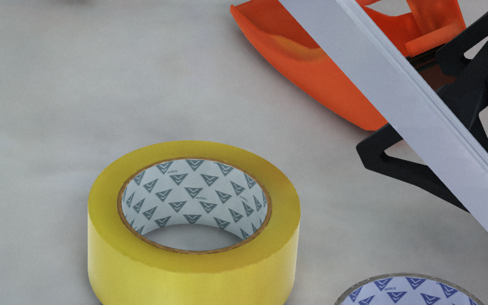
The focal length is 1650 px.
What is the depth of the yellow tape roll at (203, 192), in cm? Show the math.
True span ≈ 10.9 cm
Edge pixels: (87, 222), (299, 222)
Apparent span = 299 − 87 = 212 px
Distance from the camera = focal length × true span / apparent span = 1650 × 10.9 / 212 = 84.8 cm
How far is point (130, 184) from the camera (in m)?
0.875
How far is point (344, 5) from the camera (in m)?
0.594
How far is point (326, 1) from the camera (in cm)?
58.6
